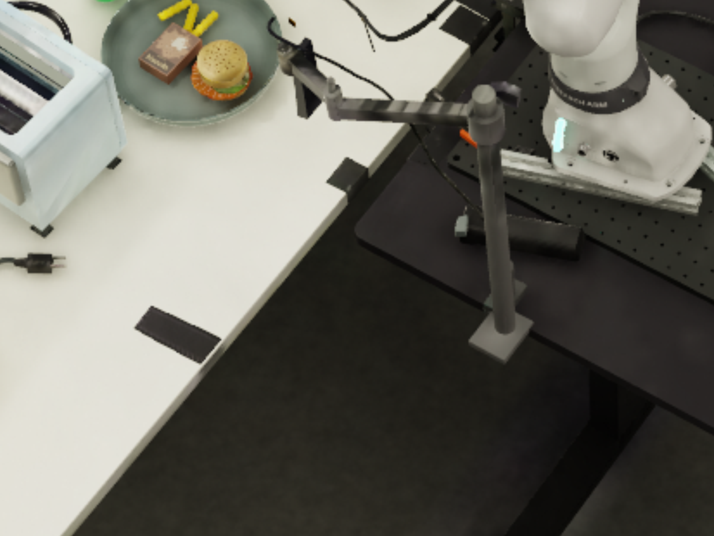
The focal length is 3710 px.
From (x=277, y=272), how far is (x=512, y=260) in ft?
1.021

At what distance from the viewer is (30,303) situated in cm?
490.3

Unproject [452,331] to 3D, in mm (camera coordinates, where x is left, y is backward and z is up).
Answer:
(-147, -5749, -98)

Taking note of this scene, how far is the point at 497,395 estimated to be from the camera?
18.640 feet

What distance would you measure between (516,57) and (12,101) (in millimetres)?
694

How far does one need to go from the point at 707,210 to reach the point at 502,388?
0.893m

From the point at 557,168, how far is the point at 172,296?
0.534 meters

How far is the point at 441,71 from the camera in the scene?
5056mm

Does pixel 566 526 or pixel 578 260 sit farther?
pixel 566 526

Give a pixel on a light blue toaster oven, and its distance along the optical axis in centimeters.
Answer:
(68, 128), 483.8 centimeters

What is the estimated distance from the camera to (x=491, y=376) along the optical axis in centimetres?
570.0

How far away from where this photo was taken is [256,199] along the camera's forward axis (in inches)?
195.50

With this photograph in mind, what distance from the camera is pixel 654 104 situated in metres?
4.810

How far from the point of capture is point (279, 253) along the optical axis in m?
4.917

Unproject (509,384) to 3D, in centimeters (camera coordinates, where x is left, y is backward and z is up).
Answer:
(-23.3, -569.0, -17.9)

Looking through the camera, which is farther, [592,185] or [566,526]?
[566,526]

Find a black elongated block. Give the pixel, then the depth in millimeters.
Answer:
[519, 227], 4847 millimeters

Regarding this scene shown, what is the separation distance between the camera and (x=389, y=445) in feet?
18.528
